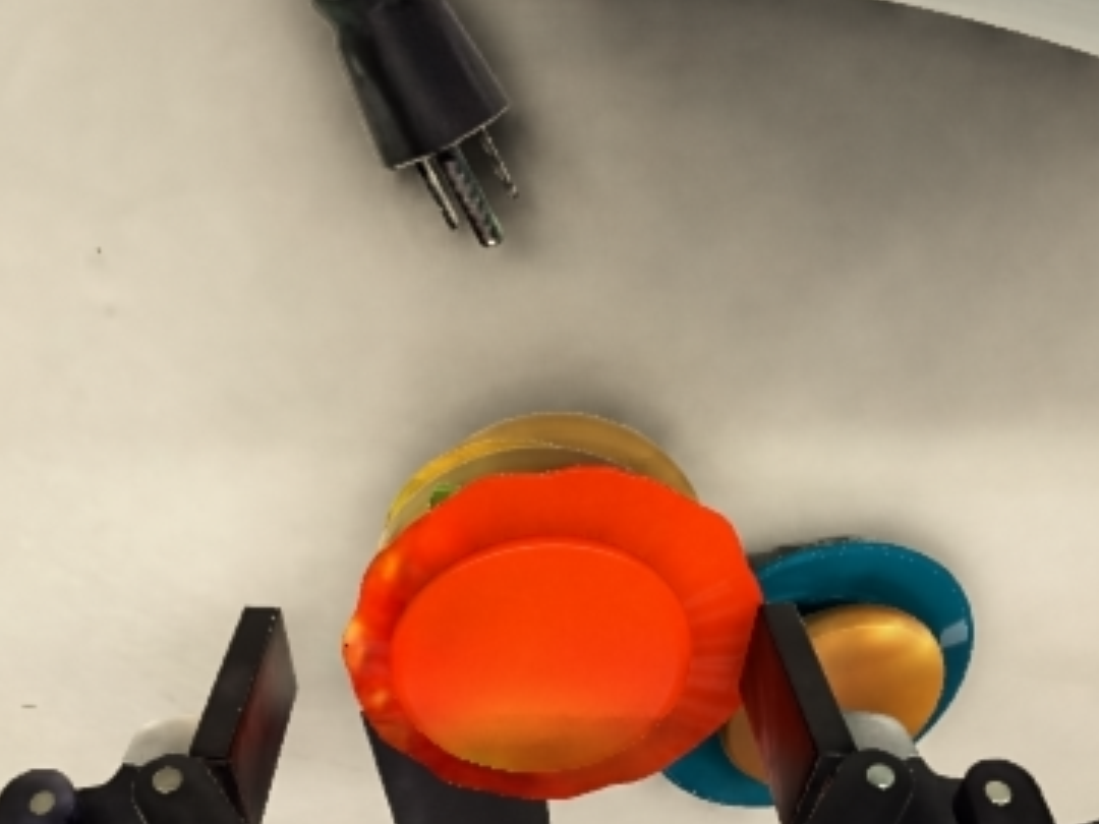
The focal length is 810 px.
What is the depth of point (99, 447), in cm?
18.0
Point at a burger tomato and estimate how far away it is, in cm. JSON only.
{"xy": [578, 587], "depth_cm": 13.2}
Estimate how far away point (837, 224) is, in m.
0.155
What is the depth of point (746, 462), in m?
0.182
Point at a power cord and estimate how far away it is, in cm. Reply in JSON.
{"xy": [407, 99], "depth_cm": 12.3}
